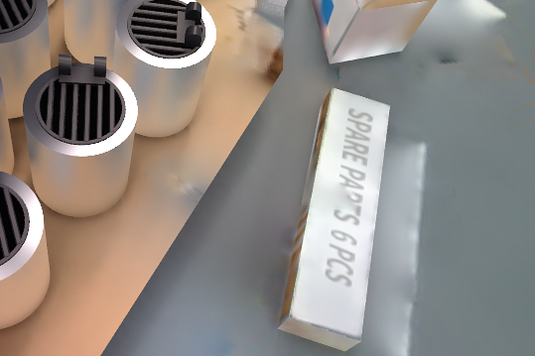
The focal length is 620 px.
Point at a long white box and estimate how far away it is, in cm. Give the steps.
Position in the image: (339, 282)
Edges: (299, 211), (375, 226)
Size in the image = √((375 - 299)² + (226 - 211)²) = 77 px
Actual size ≈ 7.8 cm
Depth = focal length × actual size / size in the image = 620 × 7.8 / 77 = 62.8 cm
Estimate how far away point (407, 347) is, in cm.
61.5
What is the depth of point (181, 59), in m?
0.504
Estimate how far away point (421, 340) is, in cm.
62.2
